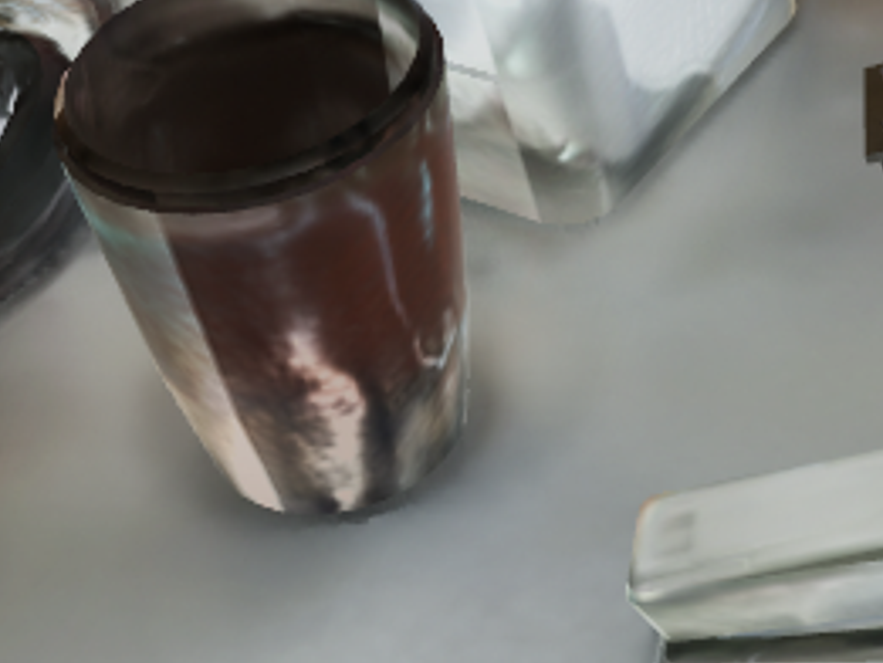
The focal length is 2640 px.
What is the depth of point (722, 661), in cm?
57.3
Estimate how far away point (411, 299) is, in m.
0.603
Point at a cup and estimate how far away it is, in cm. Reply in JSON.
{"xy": [299, 289], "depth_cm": 58.3}
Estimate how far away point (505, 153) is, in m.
0.699
